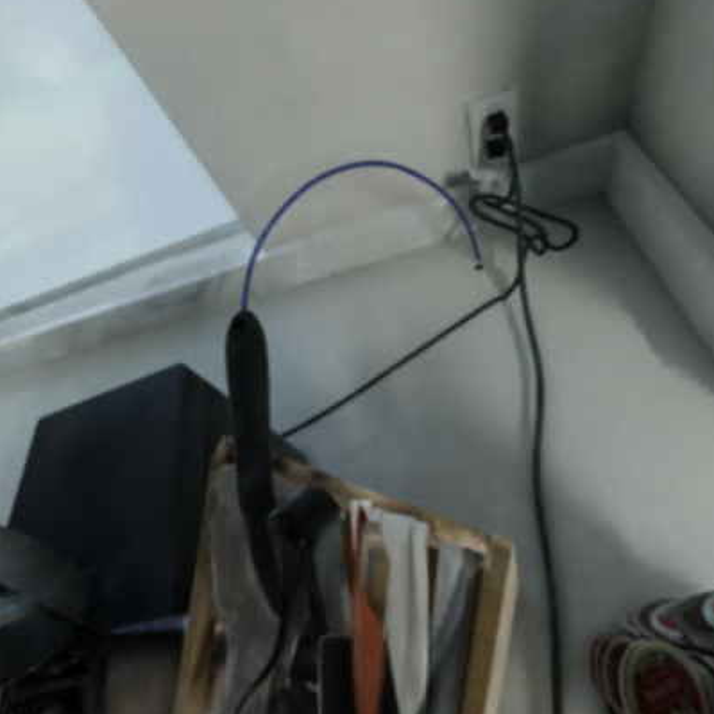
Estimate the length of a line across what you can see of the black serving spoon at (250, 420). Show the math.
Real span ≈ 16.1 cm
Opposite edges: (242, 309), (265, 599)
Span in pixels = √((265 - 242)² + (599 - 309)²) = 291 px
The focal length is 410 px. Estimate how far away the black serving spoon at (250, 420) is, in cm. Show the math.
Depth = focal length · real span / span in pixels = 410 · 16.1 / 291 = 22.7 cm
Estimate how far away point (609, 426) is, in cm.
52.6
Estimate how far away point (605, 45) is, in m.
0.545
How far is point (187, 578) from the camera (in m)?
0.317
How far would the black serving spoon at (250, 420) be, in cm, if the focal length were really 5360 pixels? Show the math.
Depth = focal length · real span / span in pixels = 5360 · 16.1 / 291 = 296.5 cm
